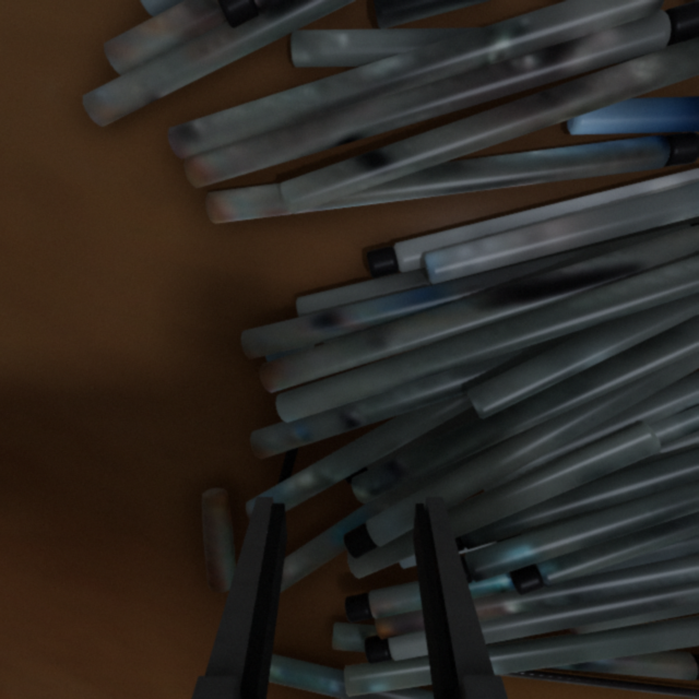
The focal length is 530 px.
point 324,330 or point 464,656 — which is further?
point 324,330

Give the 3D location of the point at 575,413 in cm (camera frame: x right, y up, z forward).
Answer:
(6.9, -2.0, 16.3)

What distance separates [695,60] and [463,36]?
0.197ft

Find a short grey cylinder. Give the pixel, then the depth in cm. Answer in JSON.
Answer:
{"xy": [222, 555], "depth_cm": 19.0}

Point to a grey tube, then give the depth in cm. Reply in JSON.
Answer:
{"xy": [487, 557], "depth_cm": 17.0}

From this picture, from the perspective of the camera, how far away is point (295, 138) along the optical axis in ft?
0.500

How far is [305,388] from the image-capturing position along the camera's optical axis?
0.165 meters

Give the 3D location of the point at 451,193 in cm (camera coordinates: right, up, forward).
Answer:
(3.1, 4.7, 16.2)

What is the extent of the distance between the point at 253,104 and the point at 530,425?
0.124 metres

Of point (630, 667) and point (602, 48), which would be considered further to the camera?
point (630, 667)

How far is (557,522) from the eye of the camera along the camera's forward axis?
17.5 centimetres

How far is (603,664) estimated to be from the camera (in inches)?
7.81

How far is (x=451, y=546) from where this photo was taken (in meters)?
0.119

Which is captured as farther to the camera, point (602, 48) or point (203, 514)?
point (203, 514)

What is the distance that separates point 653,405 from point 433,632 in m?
0.104

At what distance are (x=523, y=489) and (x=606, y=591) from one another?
0.050 meters

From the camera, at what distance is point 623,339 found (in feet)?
0.482

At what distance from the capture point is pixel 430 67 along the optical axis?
14.3 centimetres

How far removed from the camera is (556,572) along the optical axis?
172mm
